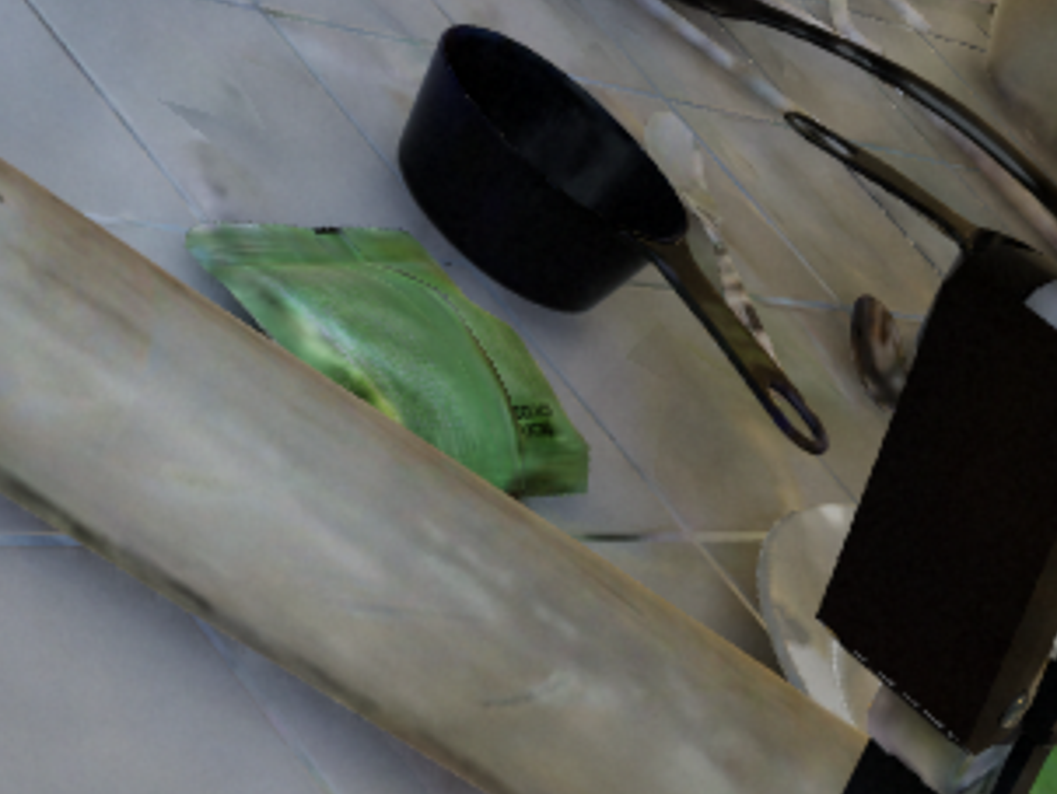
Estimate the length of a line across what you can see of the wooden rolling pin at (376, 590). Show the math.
Physical span ≈ 5.8 cm
Endpoints: (316, 688), (457, 462)
Span in pixels = sqrt((457 - 316)^2 + (688 - 462)^2) = 266 px
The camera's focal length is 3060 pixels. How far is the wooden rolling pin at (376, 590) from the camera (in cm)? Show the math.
Depth = focal length * physical span / span in pixels = 3060 * 5.8 / 266 = 66.7 cm
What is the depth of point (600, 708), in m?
0.665
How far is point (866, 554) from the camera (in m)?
0.371
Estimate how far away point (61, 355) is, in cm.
61.7
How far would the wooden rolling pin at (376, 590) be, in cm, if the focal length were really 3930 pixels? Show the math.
Depth = focal length * physical span / span in pixels = 3930 * 5.8 / 266 = 85.7 cm
